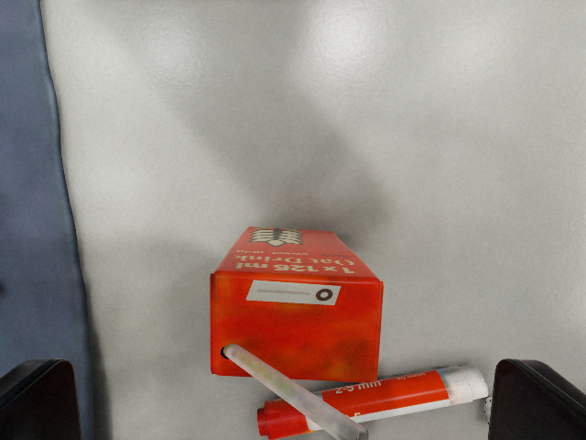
<question>Given 7.2 cm, is the red small carton near (316,295) nearer the camera than that? (yes/no)</question>
<answer>no</answer>
<question>Where along the depth axis is the spot at pixel (321,368), counting from the camera, in centimetres?</question>
<answer>10 cm</answer>
<question>What's the distance between the spot at pixel (321,368) and the straw near (298,401), in centimetres?</question>
<answer>3 cm</answer>
